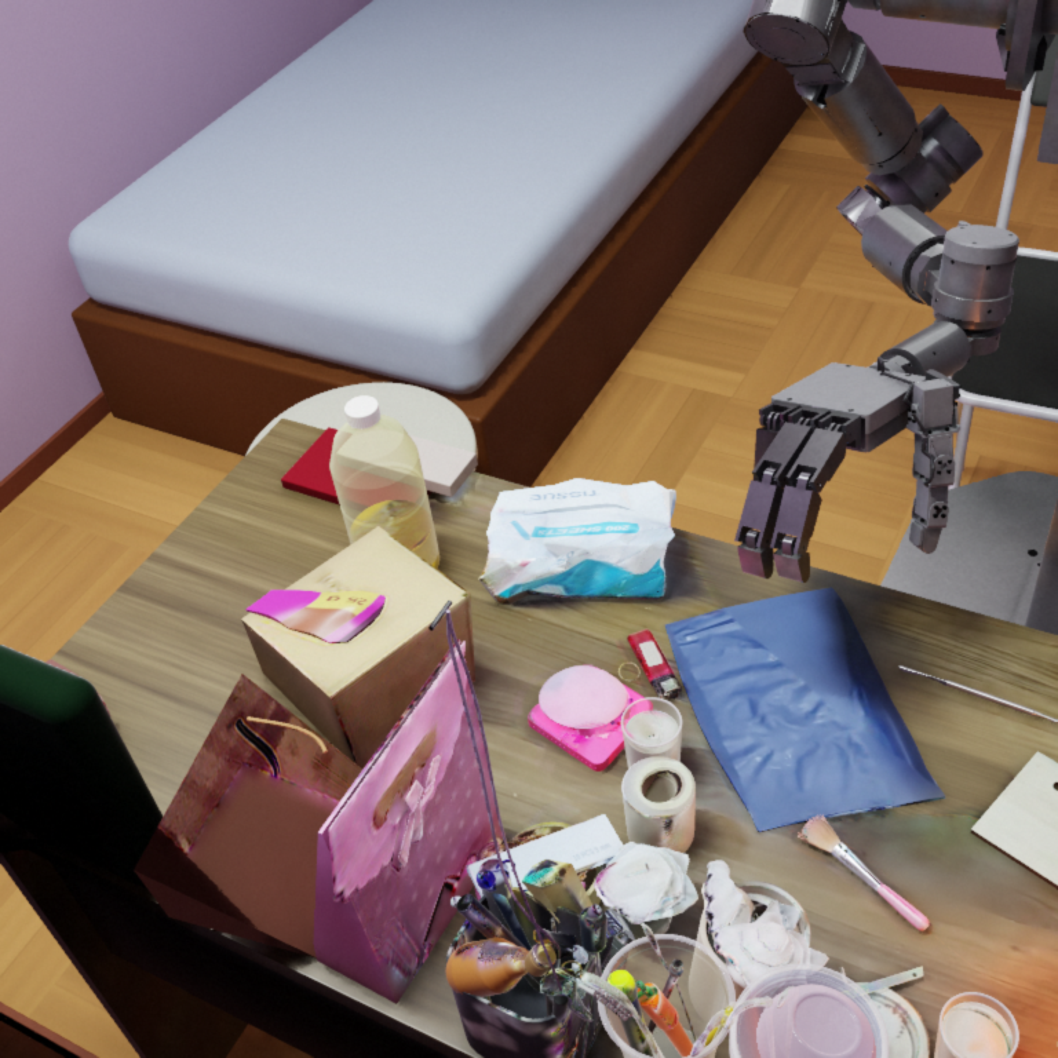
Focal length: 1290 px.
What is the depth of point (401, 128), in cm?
267.4
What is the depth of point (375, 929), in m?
0.954
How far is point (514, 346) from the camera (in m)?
2.396
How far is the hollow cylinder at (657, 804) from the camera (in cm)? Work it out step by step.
Physical size ≈ 5.8 cm
Edge pixels: (624, 804), (695, 804)
Size in pixels = 695 - 624 = 71 px
Distance from the camera = focal length · physical size / size in pixels = 1290 · 5.8 / 71 = 105.4 cm
